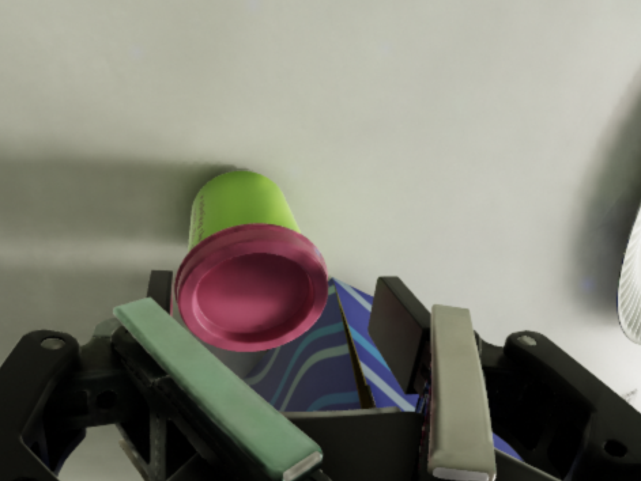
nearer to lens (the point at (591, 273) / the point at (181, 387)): the point at (181, 387)
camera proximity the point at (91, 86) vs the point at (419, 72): the point at (91, 86)
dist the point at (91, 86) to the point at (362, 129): 10.6 cm
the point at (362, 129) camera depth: 20.4 cm
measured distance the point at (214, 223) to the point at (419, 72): 9.9 cm
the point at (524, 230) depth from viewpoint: 25.8 cm
